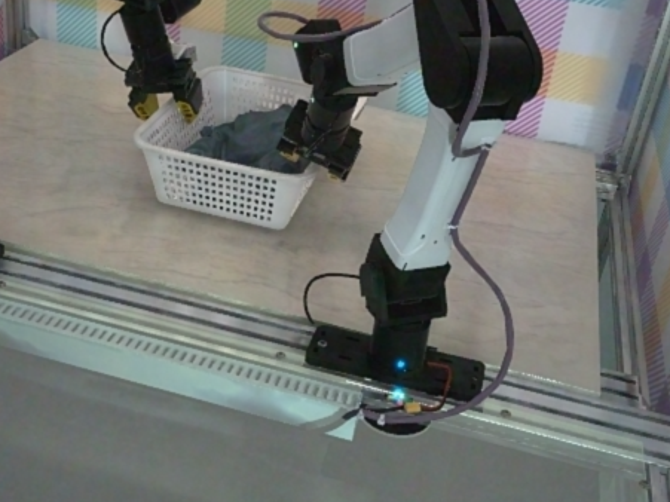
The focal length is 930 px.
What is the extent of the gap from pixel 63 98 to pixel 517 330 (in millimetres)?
898

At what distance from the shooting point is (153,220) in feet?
4.227

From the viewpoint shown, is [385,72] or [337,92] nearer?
[385,72]

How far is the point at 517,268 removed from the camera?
51.54 inches

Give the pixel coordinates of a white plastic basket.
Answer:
[283,201]

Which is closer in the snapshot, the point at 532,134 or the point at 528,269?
the point at 528,269

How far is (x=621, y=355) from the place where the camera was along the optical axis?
1.255 metres

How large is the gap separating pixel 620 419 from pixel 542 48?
809 millimetres

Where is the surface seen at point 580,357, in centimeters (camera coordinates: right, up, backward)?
(29.7, -12.8, -114.7)

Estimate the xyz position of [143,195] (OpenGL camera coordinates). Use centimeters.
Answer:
(-28.0, 8.1, -134.5)

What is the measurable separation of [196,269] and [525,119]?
2.594ft

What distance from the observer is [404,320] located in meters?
1.013

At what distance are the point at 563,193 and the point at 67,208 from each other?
787 millimetres

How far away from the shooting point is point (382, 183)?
1.479 m

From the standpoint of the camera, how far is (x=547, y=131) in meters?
1.725

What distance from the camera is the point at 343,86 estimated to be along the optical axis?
3.404 feet

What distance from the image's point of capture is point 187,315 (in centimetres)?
111.2

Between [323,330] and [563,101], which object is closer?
[323,330]
